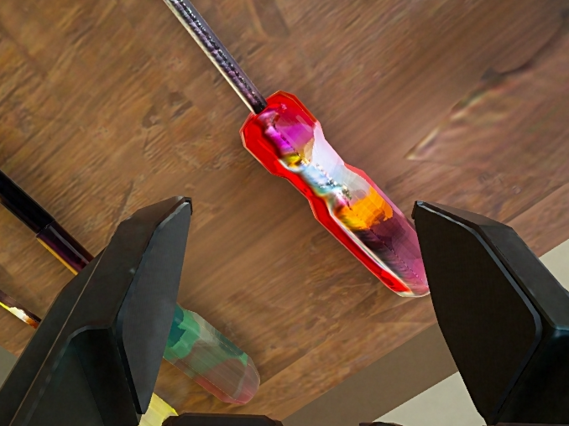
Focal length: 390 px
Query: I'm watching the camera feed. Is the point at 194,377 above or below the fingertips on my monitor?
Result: Below.
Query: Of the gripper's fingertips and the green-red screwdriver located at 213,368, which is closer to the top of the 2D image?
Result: The gripper's fingertips.
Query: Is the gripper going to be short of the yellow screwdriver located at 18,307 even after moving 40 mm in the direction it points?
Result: No.
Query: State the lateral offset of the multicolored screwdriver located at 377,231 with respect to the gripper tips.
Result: Right by 28 mm.
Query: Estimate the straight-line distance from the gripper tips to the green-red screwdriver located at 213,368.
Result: About 104 mm.
